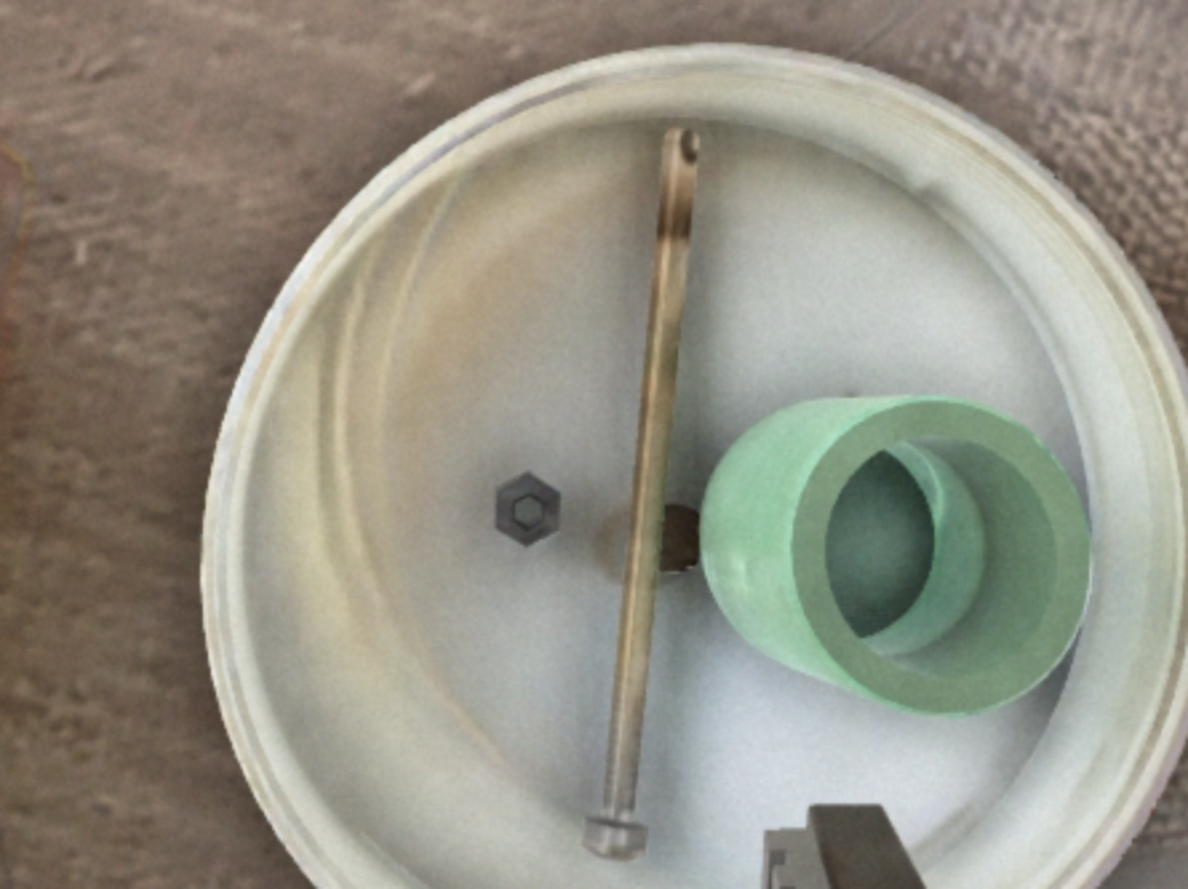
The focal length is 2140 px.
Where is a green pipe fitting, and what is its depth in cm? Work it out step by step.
Position in the image: (999, 577)
Edge pixels: (895, 395), (895, 710)
Span in pixels = 710 - 395 = 315 px
Real span ~ 2.8 cm
Distance from the camera = focal length * real span / span in pixels = 2140 * 2.8 / 315 = 19.0 cm
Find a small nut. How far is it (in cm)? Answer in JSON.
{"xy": [529, 487], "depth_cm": 21.3}
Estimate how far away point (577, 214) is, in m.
0.219
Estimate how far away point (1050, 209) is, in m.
0.200
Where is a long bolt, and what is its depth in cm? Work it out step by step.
Position in the image: (660, 353)
Edge pixels: (614, 861), (665, 133)
Span in pixels = sqrt((665 - 614)**2 + (861 - 133)**2) = 730 px
Real span ~ 7.3 cm
Distance from the camera = focal length * real span / span in pixels = 2140 * 7.3 / 730 = 21.4 cm
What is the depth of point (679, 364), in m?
0.220
